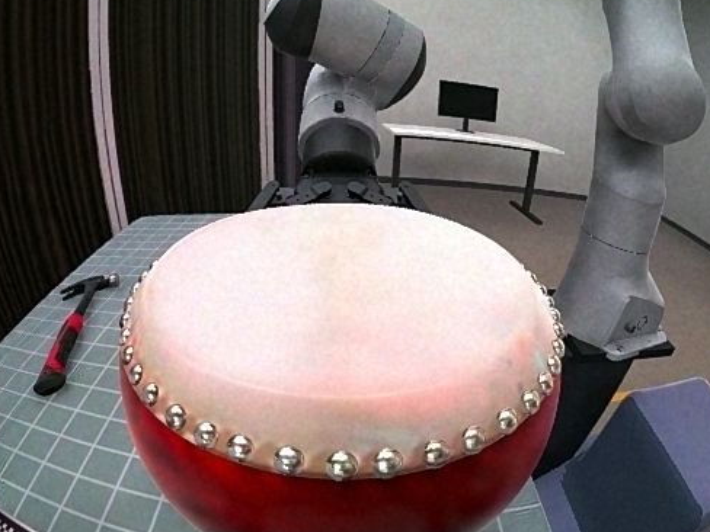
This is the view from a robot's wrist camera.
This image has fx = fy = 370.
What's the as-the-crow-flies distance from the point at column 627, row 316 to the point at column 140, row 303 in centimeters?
Around 53.6 cm
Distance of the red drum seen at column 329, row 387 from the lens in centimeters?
Around 9.7 cm
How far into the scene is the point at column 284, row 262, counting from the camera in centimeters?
Around 16.6 cm
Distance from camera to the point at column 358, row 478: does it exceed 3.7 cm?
Yes
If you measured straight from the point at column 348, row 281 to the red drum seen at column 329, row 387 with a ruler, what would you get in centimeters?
Around 6.1 cm
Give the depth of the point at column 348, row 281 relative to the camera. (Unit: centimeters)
Around 15.2 cm
